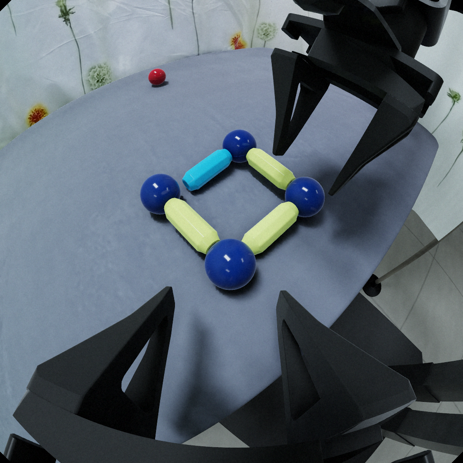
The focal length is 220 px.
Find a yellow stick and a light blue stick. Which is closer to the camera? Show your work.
Yellow stick: pixel (274, 230), depth ≈ 15.9 cm
Light blue stick: pixel (219, 161), depth ≈ 19.3 cm
Compare the depths: 15.9 < 19.3
Closer to the camera: yellow stick
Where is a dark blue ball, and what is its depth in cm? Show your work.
Position in the image: (221, 263)
Opposite edges: (204, 264), (255, 264)
Span in the image = 255 - 204 = 51 px
Physical span ≈ 3.3 cm
Distance from the camera = focal length * physical span / span in the image = 220 * 3.3 / 51 = 14.2 cm
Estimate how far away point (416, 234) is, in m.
1.062
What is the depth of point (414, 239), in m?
1.043
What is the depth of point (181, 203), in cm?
16.0
